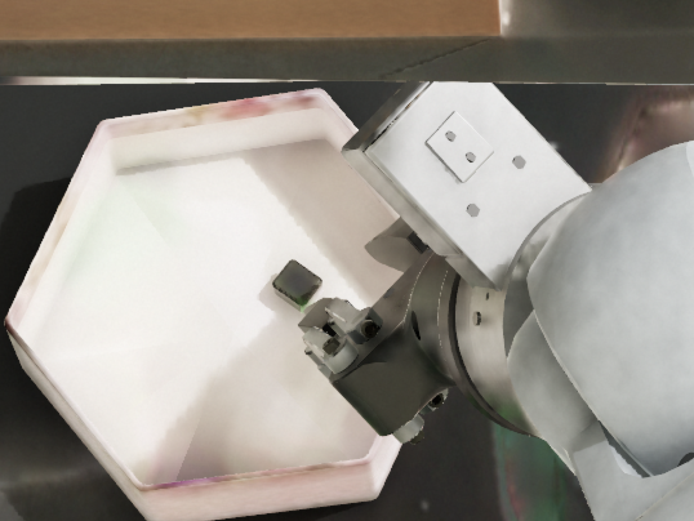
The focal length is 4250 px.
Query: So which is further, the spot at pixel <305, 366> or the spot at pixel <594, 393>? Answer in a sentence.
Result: The farther one is the spot at pixel <305, 366>.
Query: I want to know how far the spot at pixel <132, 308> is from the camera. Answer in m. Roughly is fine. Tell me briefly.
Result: Close to 1.4 m.
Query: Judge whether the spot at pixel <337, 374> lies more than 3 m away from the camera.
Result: No
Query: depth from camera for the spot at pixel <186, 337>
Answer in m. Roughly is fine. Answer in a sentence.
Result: The depth is 1.4 m.
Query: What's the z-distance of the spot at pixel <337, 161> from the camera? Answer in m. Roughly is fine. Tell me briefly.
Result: 1.5 m or so.
